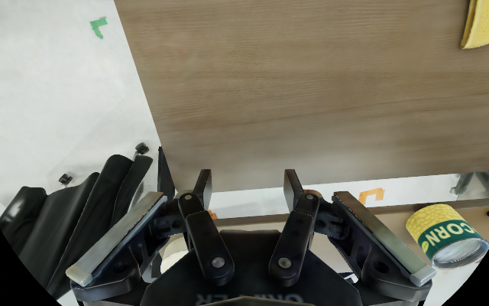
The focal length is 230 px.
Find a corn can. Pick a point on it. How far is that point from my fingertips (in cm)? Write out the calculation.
Where the fingertips would meet: at (247, 176), depth: about 19.0 cm
Corn can: at (443, 237), depth: about 28.2 cm
Ahead = object depth - fingertip depth = 28.2 - 19.0 = 9.2 cm
Right of the fingertips: about 24.0 cm
Down from the fingertips: about 8.4 cm
Total distance = sqrt(ahead^2 + right^2 + down^2) = sqrt(9.2^2 + 24.0^2 + 8.4^2) = 27.0 cm
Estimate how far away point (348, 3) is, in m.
0.294
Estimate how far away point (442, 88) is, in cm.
35.9
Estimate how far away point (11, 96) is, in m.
1.073
